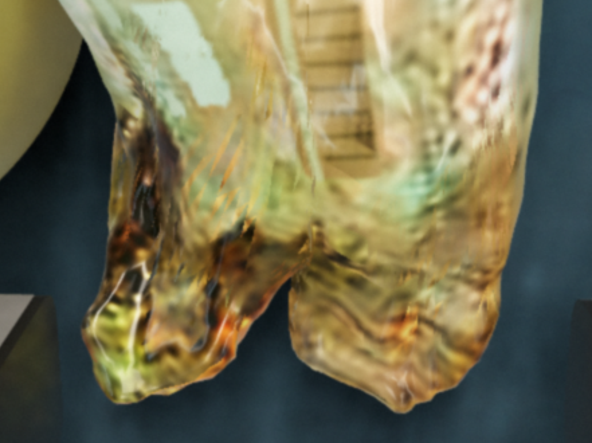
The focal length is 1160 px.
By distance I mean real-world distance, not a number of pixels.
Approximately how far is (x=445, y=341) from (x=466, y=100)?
0.123ft

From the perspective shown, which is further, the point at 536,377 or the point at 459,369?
the point at 536,377

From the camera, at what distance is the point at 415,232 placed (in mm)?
130

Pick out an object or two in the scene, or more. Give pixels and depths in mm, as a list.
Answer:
- yellow snack package (392, 40): 120 mm

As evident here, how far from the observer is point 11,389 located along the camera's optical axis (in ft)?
0.429

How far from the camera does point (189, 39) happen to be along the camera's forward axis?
130 millimetres

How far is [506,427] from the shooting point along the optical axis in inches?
7.13

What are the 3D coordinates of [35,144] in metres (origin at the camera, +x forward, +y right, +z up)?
(0.176, -0.039, 0.012)

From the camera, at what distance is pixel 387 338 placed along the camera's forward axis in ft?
0.477

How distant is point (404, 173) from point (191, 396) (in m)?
0.072

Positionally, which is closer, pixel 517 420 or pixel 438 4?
pixel 438 4

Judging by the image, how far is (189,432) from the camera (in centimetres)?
18.2

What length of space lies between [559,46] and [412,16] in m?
0.059

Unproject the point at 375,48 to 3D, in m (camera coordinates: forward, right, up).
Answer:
(0.120, 0.008, 0.018)

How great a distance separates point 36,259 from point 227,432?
0.040 meters

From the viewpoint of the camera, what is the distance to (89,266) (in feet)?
0.585

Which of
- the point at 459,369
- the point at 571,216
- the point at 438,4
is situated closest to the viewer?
the point at 438,4

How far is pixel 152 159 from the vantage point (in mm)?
155
